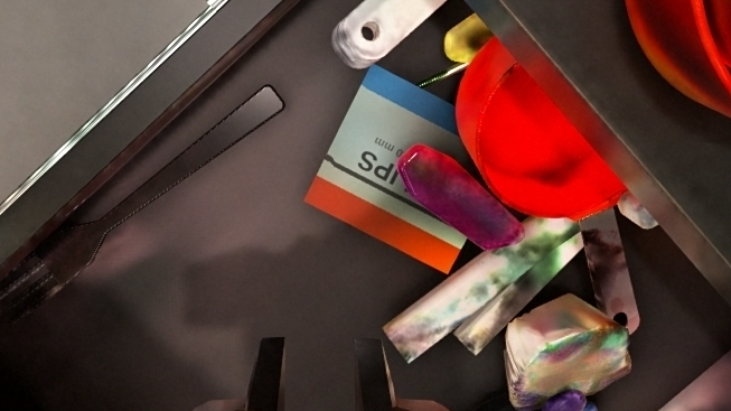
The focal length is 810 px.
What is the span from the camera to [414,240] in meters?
0.353

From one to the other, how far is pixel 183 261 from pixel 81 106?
0.752m

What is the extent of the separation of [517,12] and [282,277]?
0.622 ft

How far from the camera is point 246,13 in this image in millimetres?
276

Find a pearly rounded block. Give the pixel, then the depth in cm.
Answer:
[552,375], 35.0 cm

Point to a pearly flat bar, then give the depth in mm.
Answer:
(508, 276), 356 mm

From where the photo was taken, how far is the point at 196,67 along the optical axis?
27.8 centimetres

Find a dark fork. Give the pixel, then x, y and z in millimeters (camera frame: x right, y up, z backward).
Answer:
[262,106], at (-45, 43, -350)

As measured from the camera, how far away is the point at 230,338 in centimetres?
37.1

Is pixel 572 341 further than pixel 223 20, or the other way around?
pixel 572 341

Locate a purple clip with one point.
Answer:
(485, 229)

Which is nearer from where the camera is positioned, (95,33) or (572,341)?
(572,341)

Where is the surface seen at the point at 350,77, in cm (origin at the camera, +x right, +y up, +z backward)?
(-0.6, 5.6, -35.4)

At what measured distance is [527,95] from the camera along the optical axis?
0.332 m

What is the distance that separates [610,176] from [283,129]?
0.138 metres

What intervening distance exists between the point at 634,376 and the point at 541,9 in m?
0.230

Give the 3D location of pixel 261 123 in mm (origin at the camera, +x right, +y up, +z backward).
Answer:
(-46, 36, -351)

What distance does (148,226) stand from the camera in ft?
1.177

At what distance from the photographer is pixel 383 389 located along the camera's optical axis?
183 millimetres

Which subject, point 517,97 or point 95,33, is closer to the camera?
point 517,97

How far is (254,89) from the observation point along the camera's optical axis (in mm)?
351
